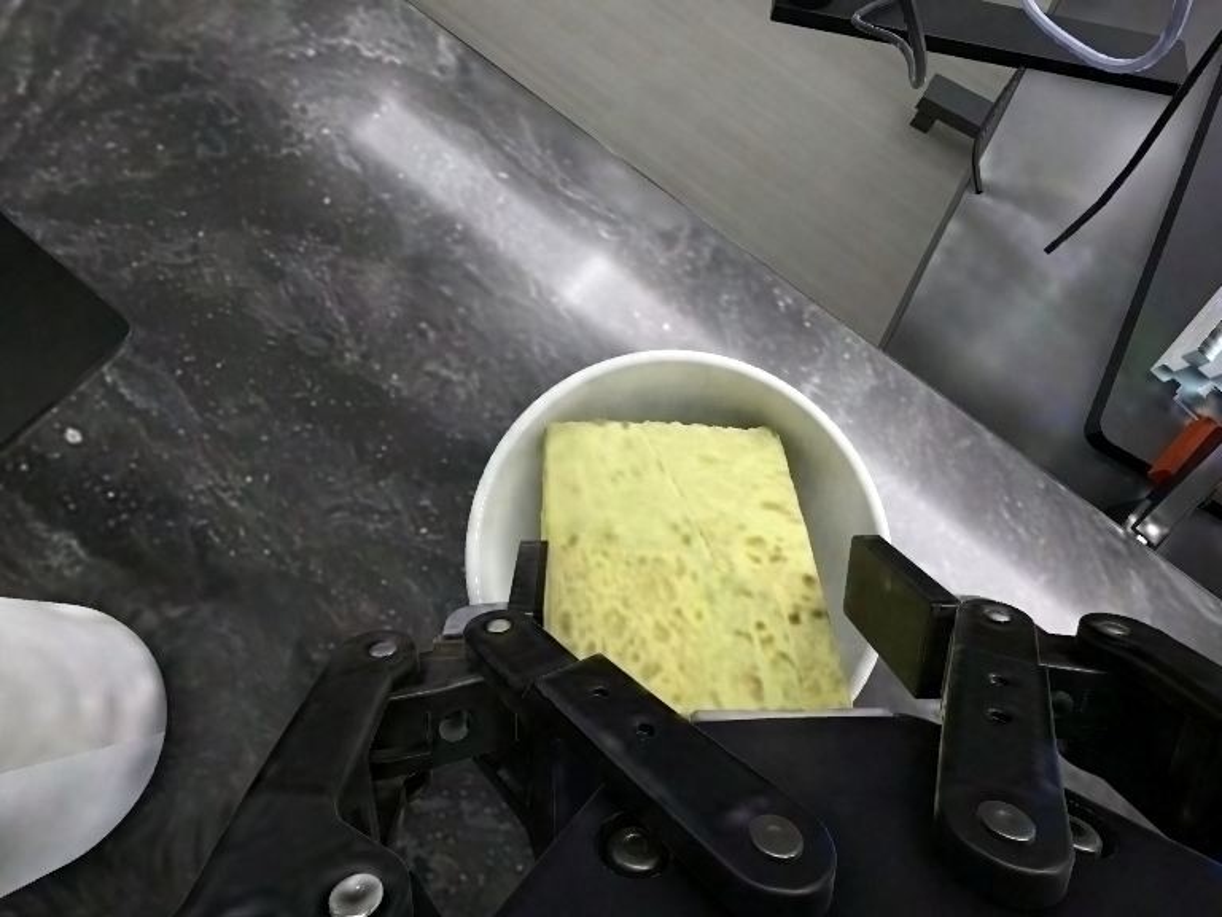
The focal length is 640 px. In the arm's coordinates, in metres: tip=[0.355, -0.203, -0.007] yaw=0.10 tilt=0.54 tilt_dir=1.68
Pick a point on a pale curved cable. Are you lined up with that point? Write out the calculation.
Pale curved cable: pixel (1148, 61)
Where the gripper would land: (687, 565)
Error right in the picture: about 0.199 m
Error up in the picture: about 0.196 m
Picture right, in the arm's axes = (cos(yaw), sin(yaw)) = (cos(0.10), sin(0.10)) = (0.995, 0.100)
Picture up, in the arm's axes = (-sin(yaw), cos(yaw)) = (-0.100, 0.995)
Move = error right * picture right + error up * picture up = 0.199 * (0.995, 0.100) + 0.196 * (-0.100, 0.995) = (0.178, 0.215) m
Goal = tip + move = (0.355, -0.203) + (0.178, 0.215) = (0.533, 0.012) m
Length of the move = sqrt(0.178^2 + 0.215^2) = 0.279 m
Lined up (within 0.02 m)? 0.279 >= 0.02, so no
